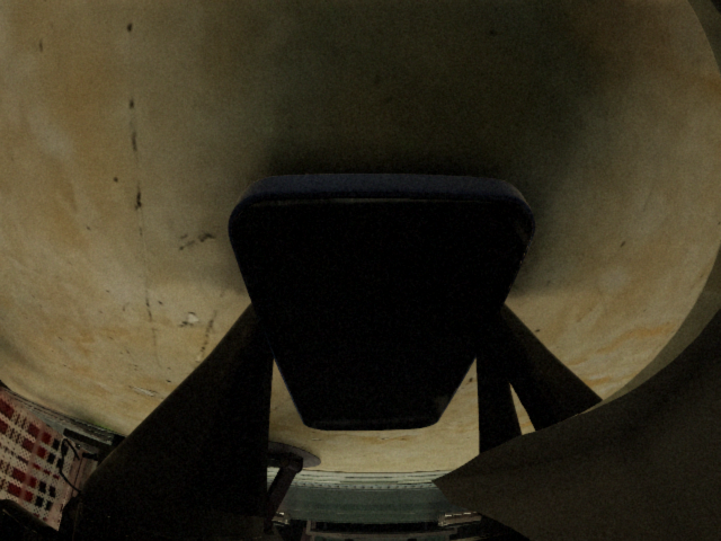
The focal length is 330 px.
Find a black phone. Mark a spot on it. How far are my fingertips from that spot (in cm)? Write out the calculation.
Where the fingertips would meet: at (378, 314), depth ≈ 10.8 cm
Black phone: at (385, 284), depth ≈ 8.2 cm
Ahead = object depth − fingertip depth = 8.2 − 10.8 = -2.6 cm
Right of the fingertips ≈ 0.1 cm
Down from the fingertips ≈ -1.1 cm
Straight-line distance = √(ahead² + right² + down²) = √((-2.6)² + 0.1² + (-1.1)²) = 2.8 cm
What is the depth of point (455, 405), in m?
0.17
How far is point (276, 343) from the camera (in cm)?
10.2
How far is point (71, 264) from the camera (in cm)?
10.6
